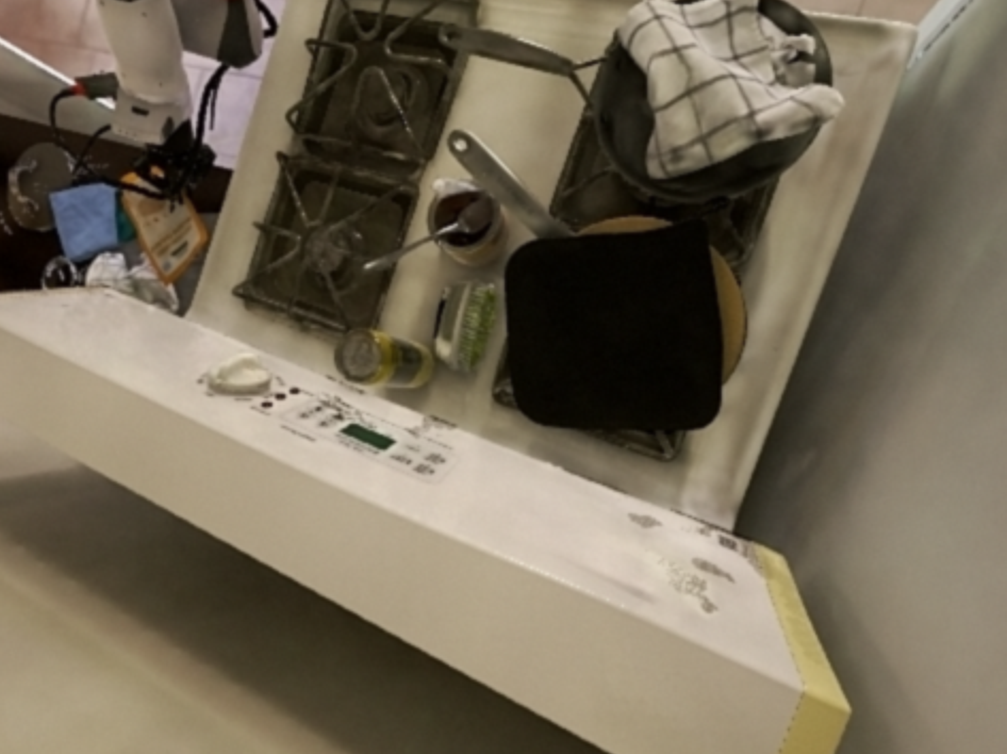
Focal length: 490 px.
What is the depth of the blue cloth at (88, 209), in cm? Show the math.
Physical size ≈ 14.8 cm
Edges: (82, 185), (99, 253)
Size in pixels = √((99 - 82)² + (253 - 185)²) = 70 px
Depth = focal length × physical size / size in pixels = 490 × 14.8 / 70 = 103.6 cm
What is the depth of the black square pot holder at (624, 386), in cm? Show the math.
Physical size ≈ 17.6 cm
Edges: (507, 313), (721, 313)
Size in pixels = 721 - 507 = 214 px
Depth = focal length × physical size / size in pixels = 490 × 17.6 / 214 = 40.3 cm
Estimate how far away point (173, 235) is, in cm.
88.0
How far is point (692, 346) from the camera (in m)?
0.394
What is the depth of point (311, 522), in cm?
33.7
